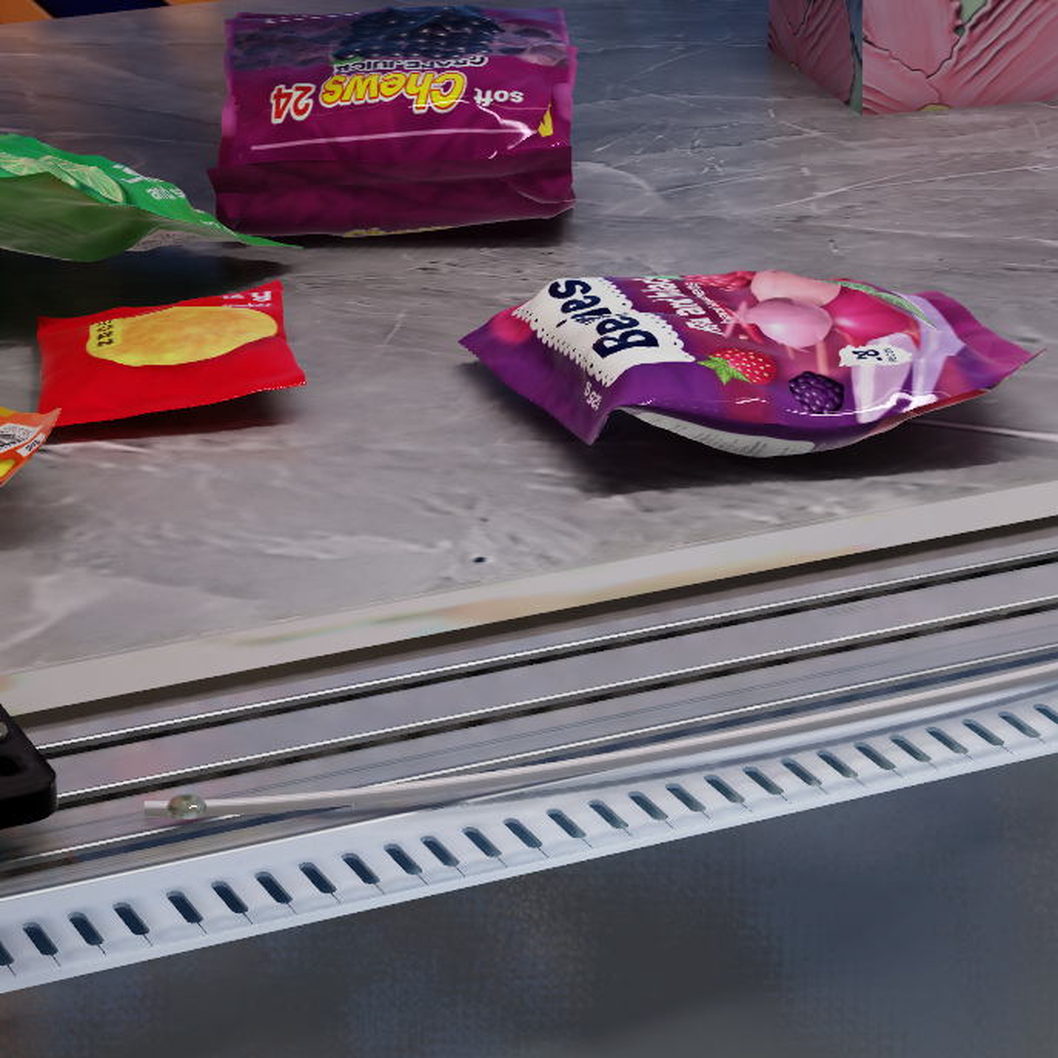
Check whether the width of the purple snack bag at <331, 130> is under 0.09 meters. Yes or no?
No
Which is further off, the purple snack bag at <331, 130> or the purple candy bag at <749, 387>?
purple snack bag
